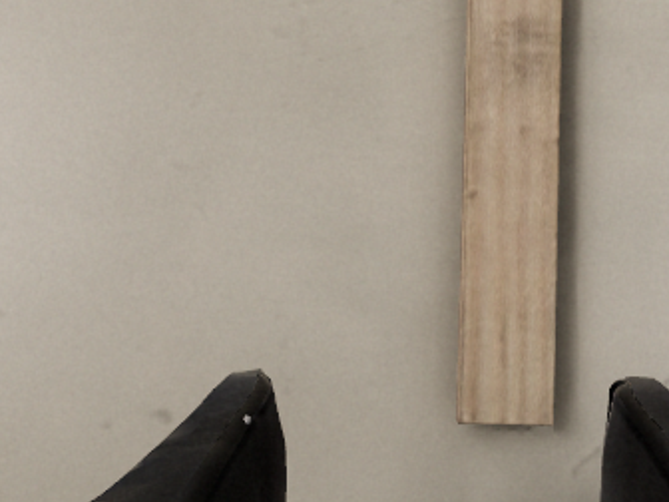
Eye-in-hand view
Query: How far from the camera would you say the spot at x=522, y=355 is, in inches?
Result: Around 6.7 in
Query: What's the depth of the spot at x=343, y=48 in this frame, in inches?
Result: Around 7.4 in
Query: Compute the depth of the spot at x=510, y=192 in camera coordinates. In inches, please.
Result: Around 6.9 in
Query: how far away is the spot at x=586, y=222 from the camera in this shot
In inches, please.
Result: Around 7.1 in
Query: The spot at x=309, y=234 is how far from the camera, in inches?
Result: Around 7.3 in
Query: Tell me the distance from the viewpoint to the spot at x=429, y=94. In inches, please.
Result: Around 7.3 in
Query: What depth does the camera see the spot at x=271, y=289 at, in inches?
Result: Around 7.2 in
